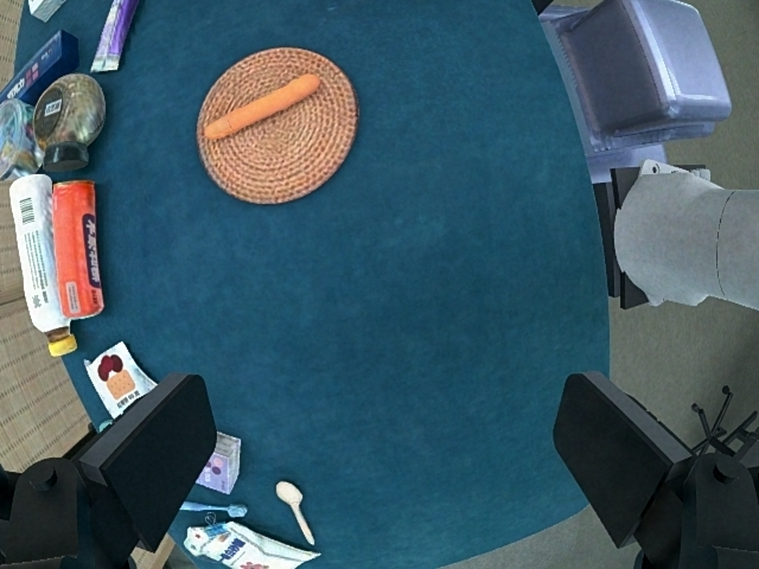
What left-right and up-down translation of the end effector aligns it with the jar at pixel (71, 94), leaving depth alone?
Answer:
You'd go 31.8 centimeters to the left and 18.6 centimeters up.
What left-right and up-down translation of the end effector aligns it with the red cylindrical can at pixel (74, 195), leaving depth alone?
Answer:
You'd go 32.1 centimeters to the left and 7.8 centimeters up.
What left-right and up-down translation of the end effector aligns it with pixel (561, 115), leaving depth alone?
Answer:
You'd go 19.7 centimeters to the right and 15.3 centimeters up.
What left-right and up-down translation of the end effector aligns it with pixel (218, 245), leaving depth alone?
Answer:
You'd go 16.2 centimeters to the left and 0.9 centimeters up.
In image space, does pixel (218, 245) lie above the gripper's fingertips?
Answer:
Yes.
